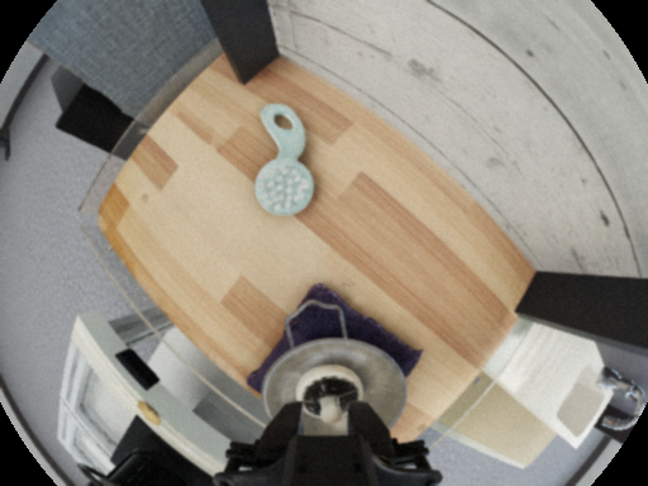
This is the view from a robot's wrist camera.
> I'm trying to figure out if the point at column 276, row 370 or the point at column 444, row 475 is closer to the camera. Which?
The point at column 276, row 370.
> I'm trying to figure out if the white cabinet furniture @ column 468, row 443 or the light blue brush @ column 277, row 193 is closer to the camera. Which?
The light blue brush.
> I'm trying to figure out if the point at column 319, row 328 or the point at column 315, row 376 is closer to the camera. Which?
The point at column 315, row 376.
